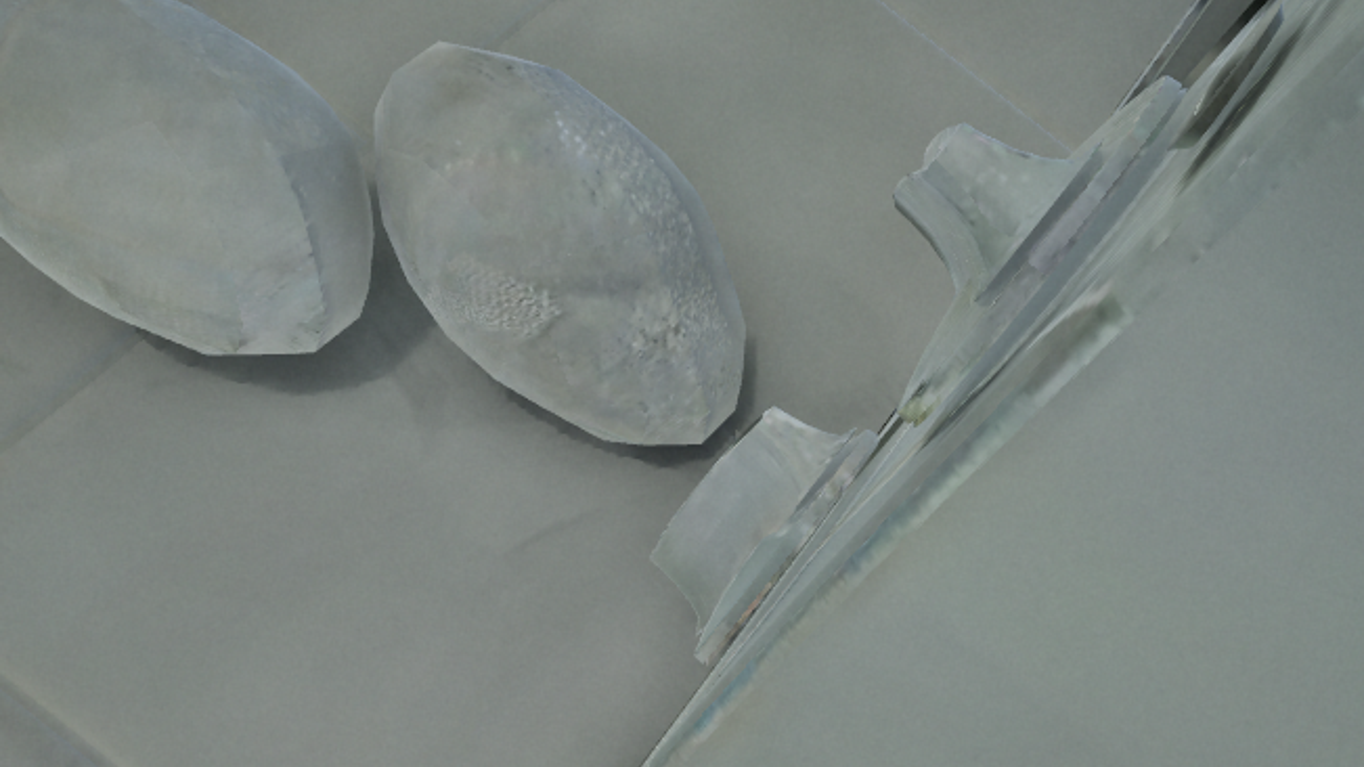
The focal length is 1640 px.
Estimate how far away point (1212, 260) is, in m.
0.105
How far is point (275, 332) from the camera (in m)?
0.241
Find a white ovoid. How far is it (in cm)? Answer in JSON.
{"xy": [110, 84], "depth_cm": 20.8}
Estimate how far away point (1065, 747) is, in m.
0.154
